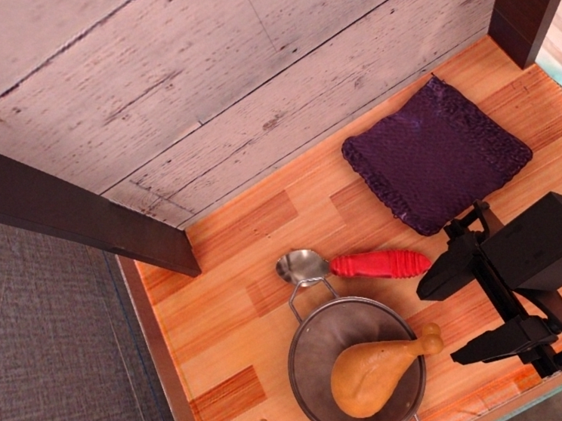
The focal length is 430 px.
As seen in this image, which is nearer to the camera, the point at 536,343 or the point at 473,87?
the point at 536,343

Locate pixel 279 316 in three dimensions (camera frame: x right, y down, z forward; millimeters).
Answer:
(-2, 91, 371)

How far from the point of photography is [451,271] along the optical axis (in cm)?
26.5

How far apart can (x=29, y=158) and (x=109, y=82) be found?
6.8 cm

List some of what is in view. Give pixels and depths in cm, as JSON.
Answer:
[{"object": "chicken drumstick", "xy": [360, 373], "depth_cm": 30.0}, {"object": "dark purple cloth", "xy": [446, 150], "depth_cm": 35.1}, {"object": "spoon", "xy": [304, 261], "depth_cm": 37.3}]

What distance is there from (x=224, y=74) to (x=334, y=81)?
0.099 metres

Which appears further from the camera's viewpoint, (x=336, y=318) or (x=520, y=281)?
(x=336, y=318)

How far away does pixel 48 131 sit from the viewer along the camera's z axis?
0.237 meters

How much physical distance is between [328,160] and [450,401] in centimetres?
21.5

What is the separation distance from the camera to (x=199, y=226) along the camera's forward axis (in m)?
0.415

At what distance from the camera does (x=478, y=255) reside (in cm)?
25.9

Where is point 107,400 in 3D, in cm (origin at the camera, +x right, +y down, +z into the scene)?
(-15.5, 17.0, 38.6)

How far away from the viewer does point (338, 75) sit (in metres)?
0.323

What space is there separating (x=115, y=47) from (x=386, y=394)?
0.898 ft

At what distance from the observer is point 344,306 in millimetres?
333

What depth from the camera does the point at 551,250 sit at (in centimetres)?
19.9

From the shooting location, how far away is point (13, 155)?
0.787 ft

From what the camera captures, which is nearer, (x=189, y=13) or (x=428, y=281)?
(x=189, y=13)
